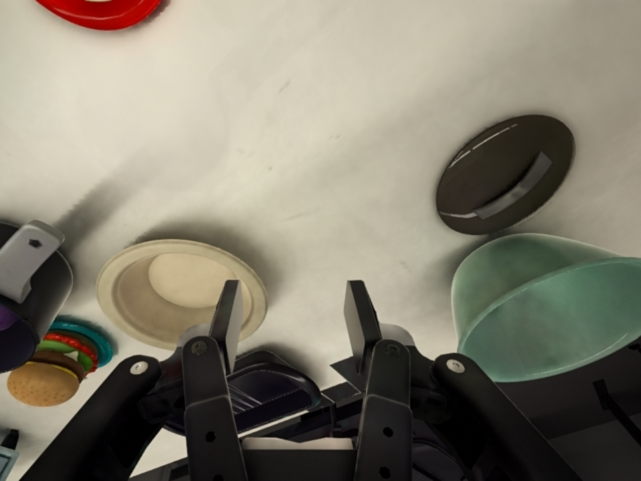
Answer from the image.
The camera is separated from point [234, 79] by 8.0 inches.
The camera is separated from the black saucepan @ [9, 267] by 7.3 inches.
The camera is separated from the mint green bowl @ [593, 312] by 13.0 inches.
